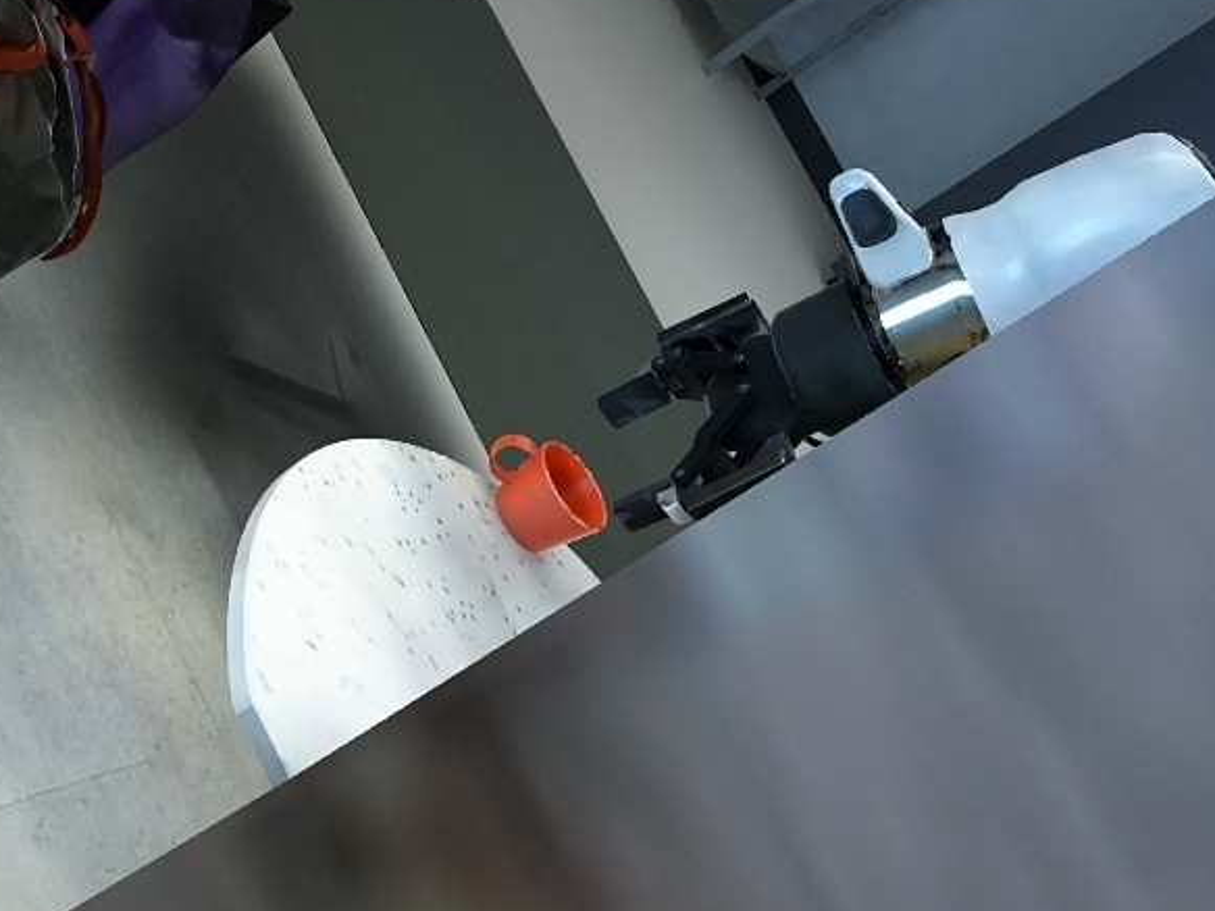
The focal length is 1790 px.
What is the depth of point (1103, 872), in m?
0.591
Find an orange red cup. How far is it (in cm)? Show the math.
Location: (527, 496)
Endpoints: (523, 436), (565, 544)
Size in pixels = sqrt((565 - 523)^2 + (544 - 436)^2) = 116 px
True size ≈ 6.5 cm
Depth = focal length * true size / size in pixels = 1790 * 6.5 / 116 = 100.3 cm
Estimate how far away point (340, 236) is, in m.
2.365
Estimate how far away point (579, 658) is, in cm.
66.7
